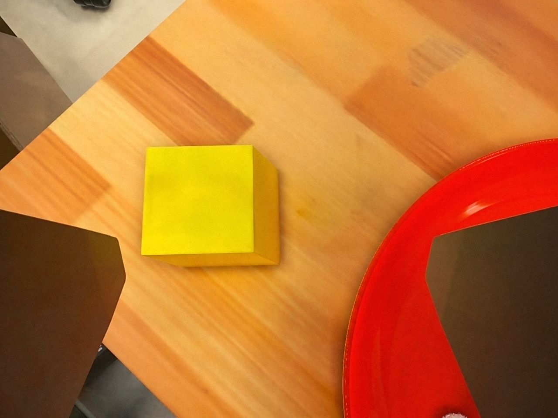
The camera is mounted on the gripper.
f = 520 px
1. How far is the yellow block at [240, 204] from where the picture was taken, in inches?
It's roughly 7.2 inches from the lens.
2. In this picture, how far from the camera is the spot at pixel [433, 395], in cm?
18.6 centimeters.
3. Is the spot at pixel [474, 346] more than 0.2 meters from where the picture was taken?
No.
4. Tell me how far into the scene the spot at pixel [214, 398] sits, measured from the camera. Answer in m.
0.189 meters from the camera.
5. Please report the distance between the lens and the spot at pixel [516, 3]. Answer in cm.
23.7 centimeters or so.
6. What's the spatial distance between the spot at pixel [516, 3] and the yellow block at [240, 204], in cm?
Just about 16.3 centimeters.
